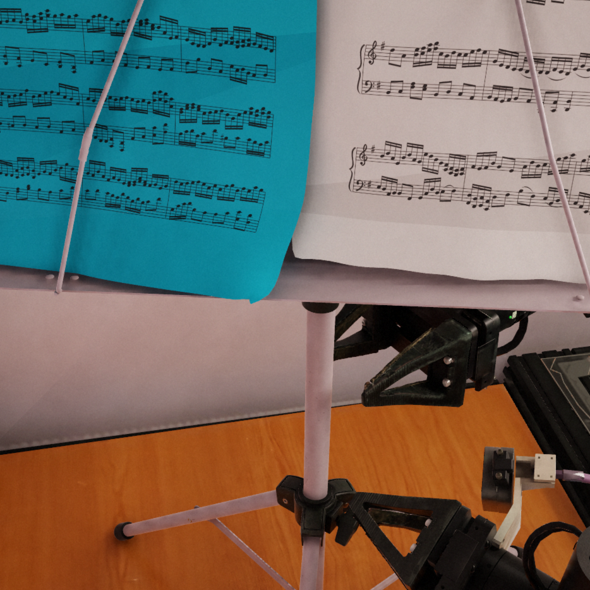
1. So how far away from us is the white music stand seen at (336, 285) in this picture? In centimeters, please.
The white music stand seen at (336, 285) has a depth from the camera of 44.0 cm.
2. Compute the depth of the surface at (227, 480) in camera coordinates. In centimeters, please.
From the lens, the surface at (227, 480) is about 96.2 cm away.
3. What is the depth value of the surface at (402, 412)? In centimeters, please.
From the lens, the surface at (402, 412) is about 105.2 cm away.
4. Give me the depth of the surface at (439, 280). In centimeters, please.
Along the camera's viewing axis, the surface at (439, 280) is 44.0 cm out.
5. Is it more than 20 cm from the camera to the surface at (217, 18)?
yes
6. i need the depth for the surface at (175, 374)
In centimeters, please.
The depth of the surface at (175, 374) is 105.0 cm.
